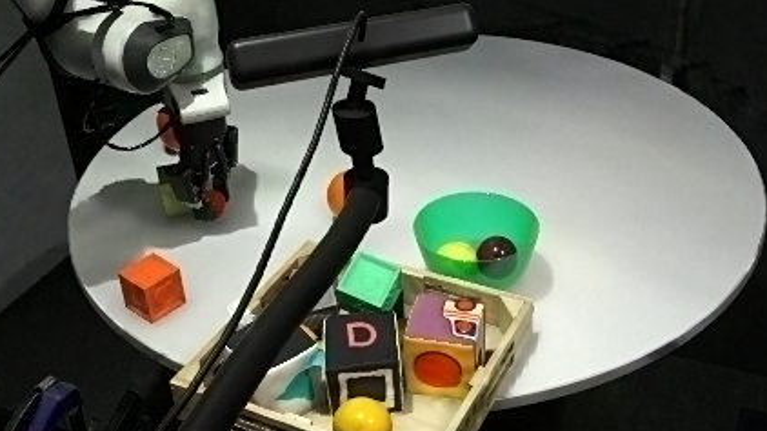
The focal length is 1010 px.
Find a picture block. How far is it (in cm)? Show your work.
Location: (457, 328)
Endpoints: (438, 396), (450, 298)
Span in the image = √((450 - 438)² + (396 - 298)²) = 99 px
Physical span ≈ 10.4 cm
Depth = focal length · physical span / span in the image = 1010 · 10.4 / 99 = 106.1 cm
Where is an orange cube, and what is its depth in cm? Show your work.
Location: (155, 279)
Endpoints: (138, 261), (168, 314)
Span in the image = √((168 - 138)² + (314 - 261)²) = 61 px
Physical span ≈ 7.4 cm
Depth = focal length · physical span / span in the image = 1010 · 7.4 / 61 = 122.5 cm
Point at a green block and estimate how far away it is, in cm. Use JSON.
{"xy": [377, 293], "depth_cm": 109.4}
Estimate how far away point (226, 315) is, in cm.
122.5
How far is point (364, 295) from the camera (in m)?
1.093
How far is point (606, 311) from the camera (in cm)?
119.6
